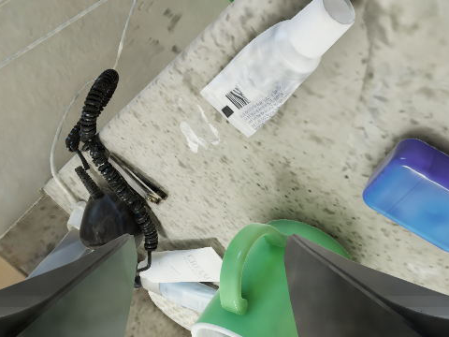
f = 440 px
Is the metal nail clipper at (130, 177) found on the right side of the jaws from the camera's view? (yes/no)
no
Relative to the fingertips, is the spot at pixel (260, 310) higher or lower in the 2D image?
lower
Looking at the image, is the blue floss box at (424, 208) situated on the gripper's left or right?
right
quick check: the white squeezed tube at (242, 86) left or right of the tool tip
right
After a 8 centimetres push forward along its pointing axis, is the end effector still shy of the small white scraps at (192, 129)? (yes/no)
yes
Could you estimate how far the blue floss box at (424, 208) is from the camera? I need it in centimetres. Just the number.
19.3
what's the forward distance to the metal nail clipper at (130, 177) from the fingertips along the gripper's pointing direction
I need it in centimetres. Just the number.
16.4
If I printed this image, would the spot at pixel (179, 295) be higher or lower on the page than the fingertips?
lower
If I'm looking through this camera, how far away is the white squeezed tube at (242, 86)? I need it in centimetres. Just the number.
20.8
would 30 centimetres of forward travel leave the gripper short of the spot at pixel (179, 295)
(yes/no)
no
